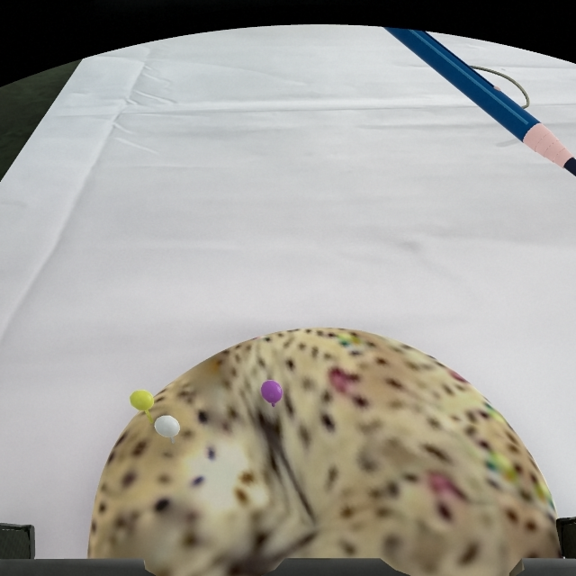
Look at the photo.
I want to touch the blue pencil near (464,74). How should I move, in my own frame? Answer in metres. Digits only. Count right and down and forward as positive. (0.050, -0.102, 0.089)
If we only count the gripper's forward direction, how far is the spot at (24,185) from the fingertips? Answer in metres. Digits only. 0.125
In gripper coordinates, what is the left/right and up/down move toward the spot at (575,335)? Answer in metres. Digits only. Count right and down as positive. (0.070, -0.028)
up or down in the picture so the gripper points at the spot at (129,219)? up
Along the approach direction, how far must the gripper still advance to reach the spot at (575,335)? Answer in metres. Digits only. 0.061
